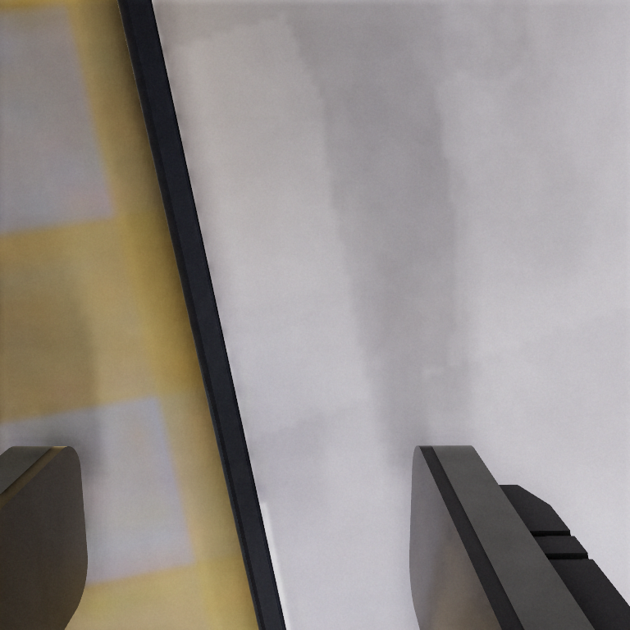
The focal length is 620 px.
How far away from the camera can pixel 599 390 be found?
9.6 cm

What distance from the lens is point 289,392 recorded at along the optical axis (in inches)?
3.55

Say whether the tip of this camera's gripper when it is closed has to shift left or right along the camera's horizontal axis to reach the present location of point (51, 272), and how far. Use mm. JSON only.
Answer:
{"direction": "left", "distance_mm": 29}

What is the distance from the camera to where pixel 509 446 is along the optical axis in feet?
0.32

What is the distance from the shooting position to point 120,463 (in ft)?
0.31

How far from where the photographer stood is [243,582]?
100 mm

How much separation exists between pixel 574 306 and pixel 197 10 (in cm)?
6.8

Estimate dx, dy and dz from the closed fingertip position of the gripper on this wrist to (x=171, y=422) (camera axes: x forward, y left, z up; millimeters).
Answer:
(17, 13, 11)

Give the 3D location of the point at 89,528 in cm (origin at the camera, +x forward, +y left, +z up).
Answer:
(9.6, 3.5, -3.3)

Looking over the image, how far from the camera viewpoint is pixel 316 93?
0.08 metres

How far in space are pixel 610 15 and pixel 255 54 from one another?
5.0 centimetres

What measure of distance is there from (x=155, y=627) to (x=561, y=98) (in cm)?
10.2

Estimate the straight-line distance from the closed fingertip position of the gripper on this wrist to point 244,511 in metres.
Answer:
0.01

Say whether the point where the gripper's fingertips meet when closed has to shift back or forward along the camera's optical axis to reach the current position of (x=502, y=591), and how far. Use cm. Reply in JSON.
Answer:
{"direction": "back", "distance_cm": 2.8}

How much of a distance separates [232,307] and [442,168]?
0.117 feet

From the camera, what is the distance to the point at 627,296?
9.4 centimetres

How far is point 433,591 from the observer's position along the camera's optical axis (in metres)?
0.07

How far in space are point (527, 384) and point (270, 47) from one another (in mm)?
61

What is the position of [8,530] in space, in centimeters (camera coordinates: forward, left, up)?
(6.2, 3.1, -2.2)

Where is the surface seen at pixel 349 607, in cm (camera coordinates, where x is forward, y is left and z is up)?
(9.8, -0.6, -4.6)

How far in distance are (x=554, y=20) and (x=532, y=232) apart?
0.096 ft

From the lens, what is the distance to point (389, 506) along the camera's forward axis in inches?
3.75
